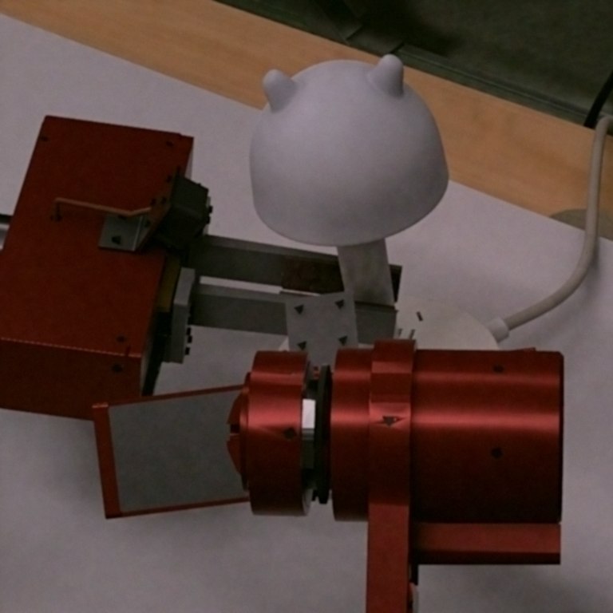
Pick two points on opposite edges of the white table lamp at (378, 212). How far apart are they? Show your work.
Actual size: about 7.1 cm
Edge pixels: (296, 241), (446, 189)
Size in the image = sqrt((446 - 296)^2 + (241 - 189)^2) = 159 px
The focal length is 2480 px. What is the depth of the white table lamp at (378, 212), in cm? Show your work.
Distance = focal length * actual size / size in the image = 2480 * 7.1 / 159 = 110.7 cm
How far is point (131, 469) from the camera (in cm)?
90.1
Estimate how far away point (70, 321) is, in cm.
109.2
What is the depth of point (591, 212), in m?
1.321
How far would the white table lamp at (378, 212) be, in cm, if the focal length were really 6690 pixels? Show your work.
Distance = focal length * actual size / size in the image = 6690 * 7.1 / 159 = 298.7 cm
